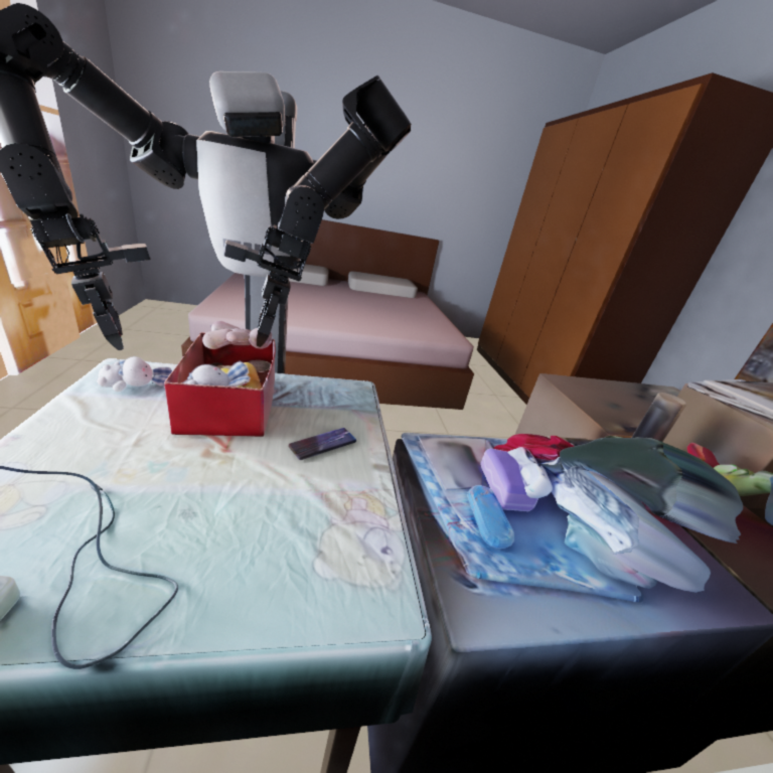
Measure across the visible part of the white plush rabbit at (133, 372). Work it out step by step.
True span ≈ 7.3 cm
Endpoints: (132, 356), (135, 386)
Span in the image = √((135 - 132)² + (386 - 356)²) = 30 px
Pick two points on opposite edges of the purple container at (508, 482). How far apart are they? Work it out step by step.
True span ≈ 15.0 cm
Endpoints: (489, 449), (524, 511)
Span in the image = √((524 - 489)² + (511 - 449)²) = 71 px
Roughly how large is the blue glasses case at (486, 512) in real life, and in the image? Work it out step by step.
True span ≈ 14.2 cm
Endpoints: (473, 486), (504, 548)
Span in the image = √((504 - 473)² + (548 - 486)²) = 69 px
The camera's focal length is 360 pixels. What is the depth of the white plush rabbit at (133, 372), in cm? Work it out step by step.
Distance from the camera = focal length · true span / span in the image = 360 · 7.3 / 30 = 87.6 cm
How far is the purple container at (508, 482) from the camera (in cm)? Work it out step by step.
Distance from the camera = focal length · true span / span in the image = 360 · 15.0 / 71 = 76.1 cm
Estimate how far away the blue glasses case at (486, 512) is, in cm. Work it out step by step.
Distance from the camera = focal length · true span / span in the image = 360 · 14.2 / 69 = 74.1 cm
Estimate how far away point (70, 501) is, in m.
0.593
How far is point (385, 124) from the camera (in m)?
0.760
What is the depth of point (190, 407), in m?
0.754
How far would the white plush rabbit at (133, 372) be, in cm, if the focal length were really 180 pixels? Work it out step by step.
Distance from the camera = focal length · true span / span in the image = 180 · 7.3 / 30 = 43.8 cm
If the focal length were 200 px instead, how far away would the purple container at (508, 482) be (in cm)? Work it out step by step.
Distance from the camera = focal length · true span / span in the image = 200 · 15.0 / 71 = 42.3 cm
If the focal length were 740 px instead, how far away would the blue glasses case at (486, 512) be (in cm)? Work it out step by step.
Distance from the camera = focal length · true span / span in the image = 740 · 14.2 / 69 = 152.3 cm
